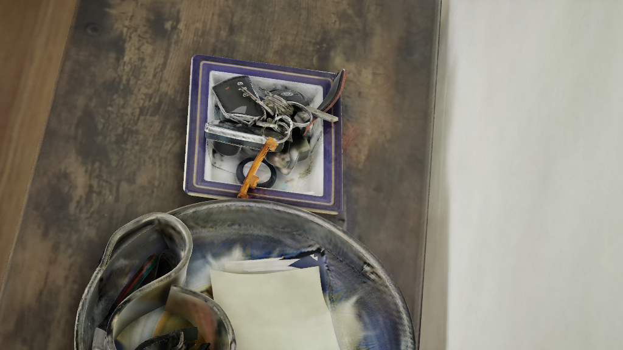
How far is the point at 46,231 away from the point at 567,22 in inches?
19.39

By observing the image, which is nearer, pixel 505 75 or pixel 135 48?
pixel 505 75

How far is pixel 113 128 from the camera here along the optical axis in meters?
1.435

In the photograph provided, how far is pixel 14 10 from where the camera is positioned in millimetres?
2494

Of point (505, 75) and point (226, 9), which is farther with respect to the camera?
point (226, 9)

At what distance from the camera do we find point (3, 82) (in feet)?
7.884

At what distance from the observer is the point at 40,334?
129.2cm

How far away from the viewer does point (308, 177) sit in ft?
4.728

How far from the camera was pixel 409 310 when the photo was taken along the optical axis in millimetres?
1383

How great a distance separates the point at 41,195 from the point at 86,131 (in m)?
0.084

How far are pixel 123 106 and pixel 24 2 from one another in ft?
3.649

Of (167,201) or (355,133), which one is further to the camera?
(355,133)

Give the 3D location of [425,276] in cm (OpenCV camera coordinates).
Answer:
(10.6, 9.5, 146.5)

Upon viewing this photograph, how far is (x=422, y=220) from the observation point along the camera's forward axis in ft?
4.742

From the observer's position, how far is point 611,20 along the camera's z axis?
3.353ft

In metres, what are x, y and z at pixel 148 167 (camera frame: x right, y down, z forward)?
(-0.147, -0.007, 1.417)

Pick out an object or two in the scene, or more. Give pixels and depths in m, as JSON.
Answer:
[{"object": "car key", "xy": [253, 135], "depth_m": 1.400}]

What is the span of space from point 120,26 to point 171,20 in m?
0.051
